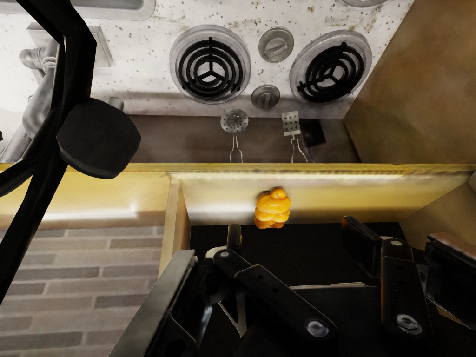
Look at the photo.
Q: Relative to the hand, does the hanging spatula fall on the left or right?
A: Right.
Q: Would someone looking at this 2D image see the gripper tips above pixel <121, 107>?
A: No.
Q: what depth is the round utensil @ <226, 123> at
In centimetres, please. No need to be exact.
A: Approximately 39 centimeters.
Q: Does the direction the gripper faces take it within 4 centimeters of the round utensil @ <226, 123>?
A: No.
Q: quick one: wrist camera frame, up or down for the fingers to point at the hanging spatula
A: Up.
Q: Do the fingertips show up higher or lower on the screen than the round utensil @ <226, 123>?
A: Lower.
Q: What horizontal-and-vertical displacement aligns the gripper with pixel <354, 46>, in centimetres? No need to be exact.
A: 15 centimeters to the right / 19 centimeters up.
